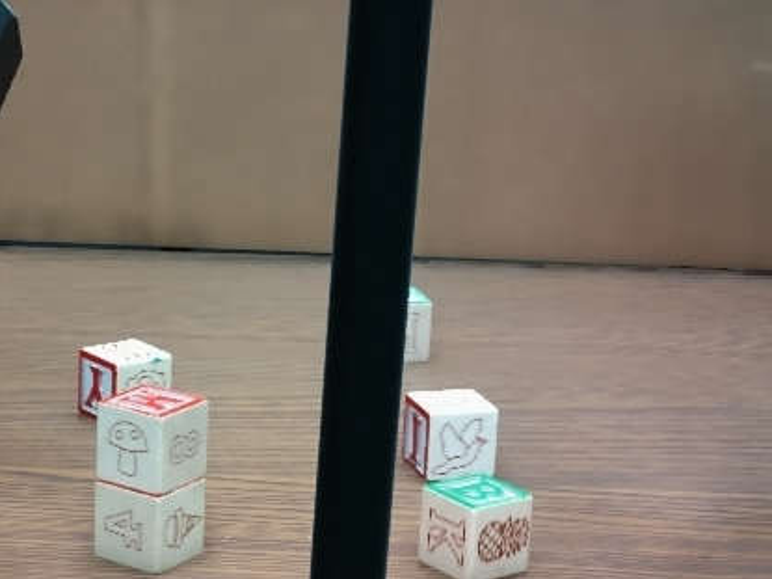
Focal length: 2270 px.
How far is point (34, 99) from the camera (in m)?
1.274
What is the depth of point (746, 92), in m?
1.259
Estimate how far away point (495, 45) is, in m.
1.257
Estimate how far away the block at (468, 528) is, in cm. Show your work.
Real size ≈ 4.0 cm
Edges: (420, 525), (530, 532)
Size in pixels = sqrt((530 - 420)^2 + (532 - 525)^2) = 110 px
Depth = focal length * real size / size in pixels = 2270 * 4.0 / 110 = 82.5 cm
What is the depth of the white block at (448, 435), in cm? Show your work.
Real size ≈ 4.1 cm
Edges: (403, 435), (496, 435)
Size in pixels = 496 - 403 = 93 px
Depth = focal length * real size / size in pixels = 2270 * 4.1 / 93 = 100.1 cm
